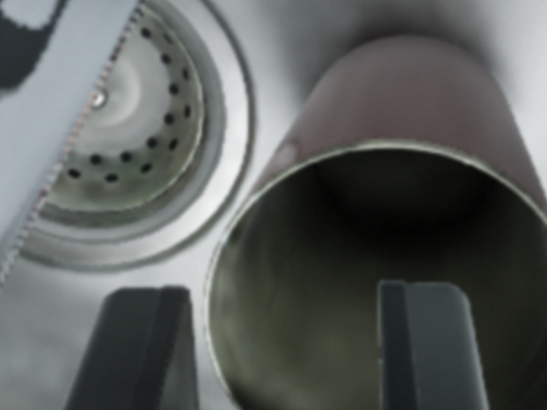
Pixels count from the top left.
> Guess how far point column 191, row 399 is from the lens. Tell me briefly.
Point column 191, row 399 lies at roughly 9.6 cm from the camera.
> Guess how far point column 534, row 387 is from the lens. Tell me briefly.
Point column 534, row 387 lies at roughly 30.8 cm from the camera.
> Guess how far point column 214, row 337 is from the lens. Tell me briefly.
Point column 214, row 337 lies at roughly 30.2 cm from the camera.
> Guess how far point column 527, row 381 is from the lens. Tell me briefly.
Point column 527, row 381 lies at roughly 31.2 cm from the camera.
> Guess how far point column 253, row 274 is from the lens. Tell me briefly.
Point column 253, row 274 lies at roughly 33.5 cm from the camera.
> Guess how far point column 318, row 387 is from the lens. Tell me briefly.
Point column 318, row 387 lies at roughly 33.3 cm from the camera.
